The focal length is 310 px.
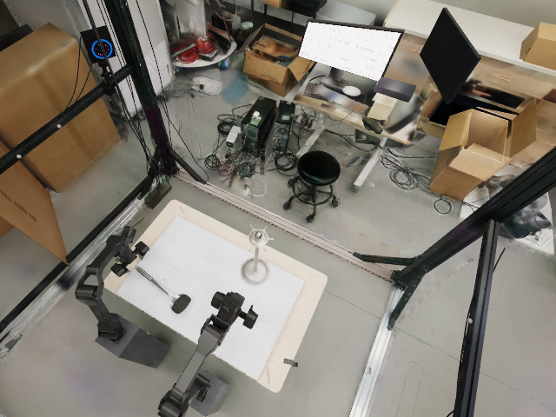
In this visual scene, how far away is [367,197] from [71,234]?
2.417m

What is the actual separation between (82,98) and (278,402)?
208.6 centimetres

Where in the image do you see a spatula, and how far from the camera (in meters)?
(176, 303), 1.445 meters

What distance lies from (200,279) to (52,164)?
1723mm

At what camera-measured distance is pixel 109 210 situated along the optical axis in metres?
2.413

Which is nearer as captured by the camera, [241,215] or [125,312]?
[125,312]

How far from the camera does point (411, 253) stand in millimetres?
2428

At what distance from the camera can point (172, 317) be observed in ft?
4.650

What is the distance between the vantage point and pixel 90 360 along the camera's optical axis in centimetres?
186.1

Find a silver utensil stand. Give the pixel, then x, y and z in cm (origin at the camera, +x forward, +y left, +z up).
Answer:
(250, 271), at (154.9, 14.3, -32.1)

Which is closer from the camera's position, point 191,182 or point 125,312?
point 125,312

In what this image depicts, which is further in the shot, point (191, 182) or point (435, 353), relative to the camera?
point (191, 182)

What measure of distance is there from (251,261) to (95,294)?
2.398 ft

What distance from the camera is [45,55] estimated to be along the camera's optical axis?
1.956 m

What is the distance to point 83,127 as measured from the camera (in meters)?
2.440

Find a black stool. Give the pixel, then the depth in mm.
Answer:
[324,163], 2256 mm

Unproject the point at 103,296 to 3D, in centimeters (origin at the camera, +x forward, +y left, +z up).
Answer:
(206.5, 121.8, -61.6)

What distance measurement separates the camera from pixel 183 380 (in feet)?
3.012

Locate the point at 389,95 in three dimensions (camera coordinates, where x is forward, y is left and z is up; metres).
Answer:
(2.154, -0.762, 0.774)

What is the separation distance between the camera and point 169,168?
2558 mm
